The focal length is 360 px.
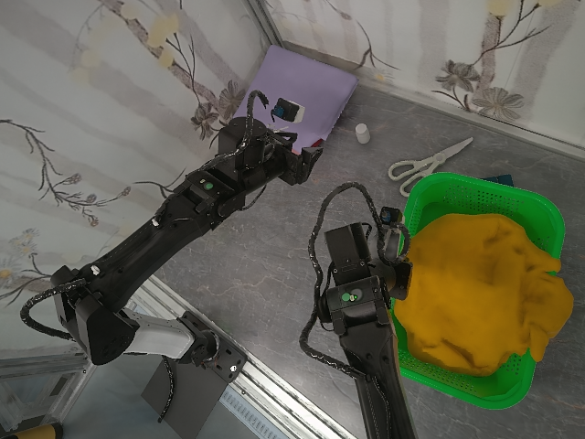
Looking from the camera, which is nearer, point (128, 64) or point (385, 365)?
point (385, 365)

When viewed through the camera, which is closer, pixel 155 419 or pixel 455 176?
pixel 455 176

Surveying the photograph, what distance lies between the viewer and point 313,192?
0.889 meters

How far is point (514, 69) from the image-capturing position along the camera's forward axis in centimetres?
67.4

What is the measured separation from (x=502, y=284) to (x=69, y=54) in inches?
33.88

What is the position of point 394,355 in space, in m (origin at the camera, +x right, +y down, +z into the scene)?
(0.114, 0.152, 0.400)

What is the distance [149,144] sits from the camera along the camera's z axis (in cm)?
85.4

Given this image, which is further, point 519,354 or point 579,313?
point 579,313

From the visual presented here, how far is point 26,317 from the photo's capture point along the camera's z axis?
18.61 inches

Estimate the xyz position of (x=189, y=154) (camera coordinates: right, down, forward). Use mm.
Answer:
(-280, -178, 972)

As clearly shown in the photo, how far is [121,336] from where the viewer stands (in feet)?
1.657

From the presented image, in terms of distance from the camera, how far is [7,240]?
0.692 meters

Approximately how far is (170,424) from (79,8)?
0.881 meters

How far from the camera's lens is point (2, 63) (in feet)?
1.846

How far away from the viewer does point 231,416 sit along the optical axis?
804 mm

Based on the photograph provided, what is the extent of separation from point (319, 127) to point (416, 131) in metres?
0.229

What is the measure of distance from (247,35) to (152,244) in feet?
2.247
